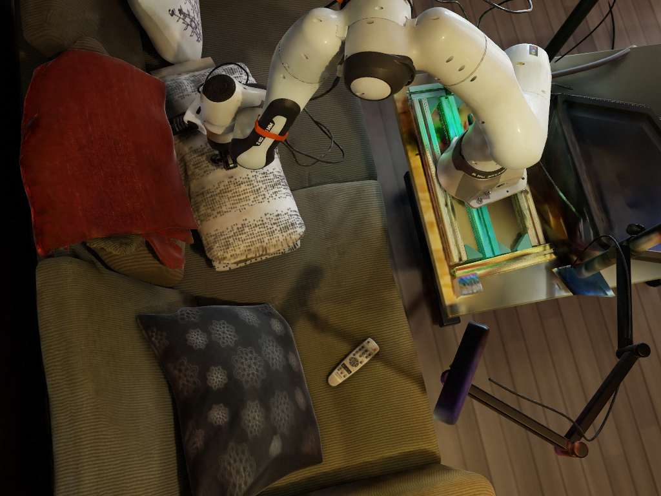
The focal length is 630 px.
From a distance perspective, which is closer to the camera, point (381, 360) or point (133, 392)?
point (133, 392)

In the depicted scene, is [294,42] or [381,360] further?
[381,360]

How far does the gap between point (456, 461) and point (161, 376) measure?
1.20 meters

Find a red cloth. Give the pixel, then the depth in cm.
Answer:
(77, 110), 139.5 cm

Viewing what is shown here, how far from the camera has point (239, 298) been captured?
1769 mm

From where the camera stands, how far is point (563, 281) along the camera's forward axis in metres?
1.51

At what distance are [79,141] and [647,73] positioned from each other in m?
1.49

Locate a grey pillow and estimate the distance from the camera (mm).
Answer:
(254,352), 1513 mm

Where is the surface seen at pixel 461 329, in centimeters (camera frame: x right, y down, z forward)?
(47.8, 29.5, 230.0)

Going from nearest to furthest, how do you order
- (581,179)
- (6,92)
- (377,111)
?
(581,179)
(6,92)
(377,111)

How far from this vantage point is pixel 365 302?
69.88 inches

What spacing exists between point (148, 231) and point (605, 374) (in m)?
1.75

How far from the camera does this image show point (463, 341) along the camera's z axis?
1038 mm

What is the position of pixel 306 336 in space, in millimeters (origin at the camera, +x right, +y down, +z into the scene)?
(-65, 246, 1754)

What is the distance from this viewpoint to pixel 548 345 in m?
2.32

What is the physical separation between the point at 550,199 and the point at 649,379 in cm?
112.7

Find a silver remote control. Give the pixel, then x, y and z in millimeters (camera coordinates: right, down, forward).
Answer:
(346,367), at (43, 323, 1708)

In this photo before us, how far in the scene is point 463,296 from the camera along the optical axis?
58.63 inches

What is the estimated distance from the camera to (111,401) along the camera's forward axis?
1264 mm

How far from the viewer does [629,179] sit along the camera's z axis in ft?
4.77
